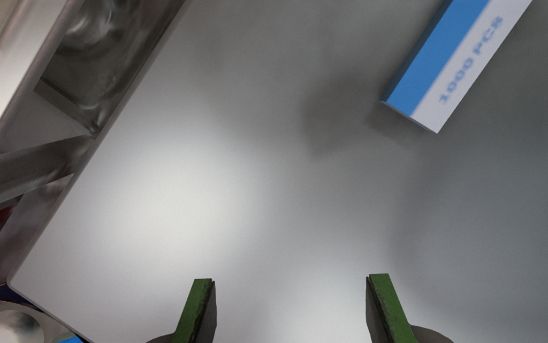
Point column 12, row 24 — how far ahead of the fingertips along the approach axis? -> 2.4 centimetres
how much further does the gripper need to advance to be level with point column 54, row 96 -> 19.7 centimetres
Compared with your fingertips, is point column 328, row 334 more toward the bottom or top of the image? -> bottom
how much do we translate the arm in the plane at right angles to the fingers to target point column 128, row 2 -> left: 13.2 centimetres, up: 13.0 centimetres
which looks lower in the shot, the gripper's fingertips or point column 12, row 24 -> the gripper's fingertips
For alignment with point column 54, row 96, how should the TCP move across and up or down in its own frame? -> left: 20.6 centimetres, up: 5.4 centimetres
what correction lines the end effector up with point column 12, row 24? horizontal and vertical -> left: 11.0 centimetres, up: 10.4 centimetres
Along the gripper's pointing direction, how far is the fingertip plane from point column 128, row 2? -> 20.0 centimetres
